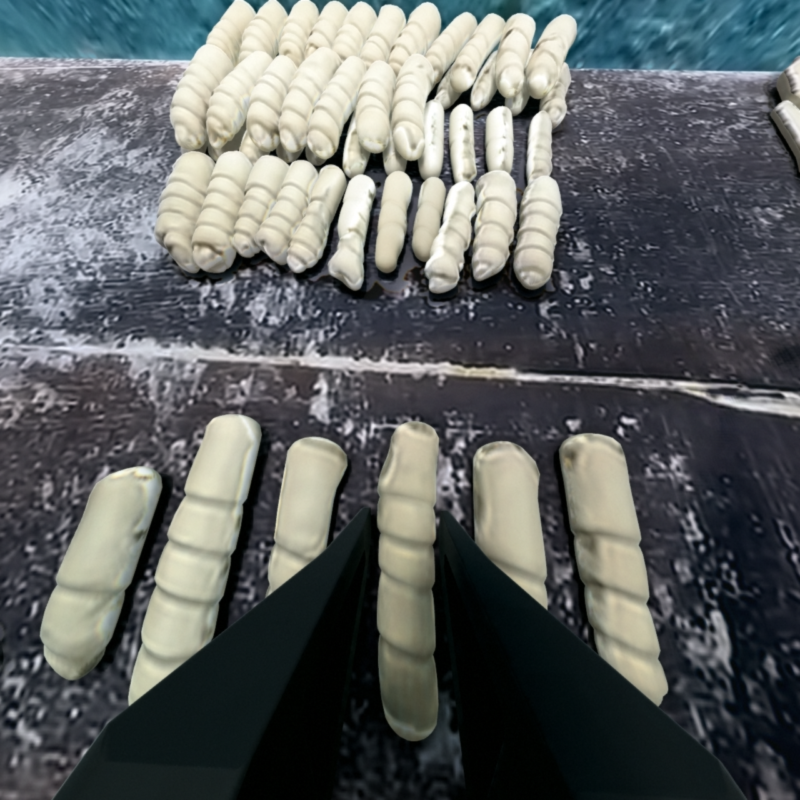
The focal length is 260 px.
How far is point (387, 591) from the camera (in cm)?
9.0
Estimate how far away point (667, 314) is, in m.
0.148
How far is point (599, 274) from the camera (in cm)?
15.9
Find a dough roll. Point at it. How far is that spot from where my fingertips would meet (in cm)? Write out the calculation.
Where the fingertips would meet: at (405, 523), depth ≈ 10.4 cm
Dough roll: at (405, 544), depth ≈ 9.3 cm
Forward = object depth − fingertip depth = 9.3 − 10.4 = -1.1 cm
Right of the fingertips ≈ 0.0 cm
Down from the fingertips ≈ 0.3 cm
Total distance = √(forward² + right² + down²) = √((-1.1)² + 0.0² + 0.3²) = 1.1 cm
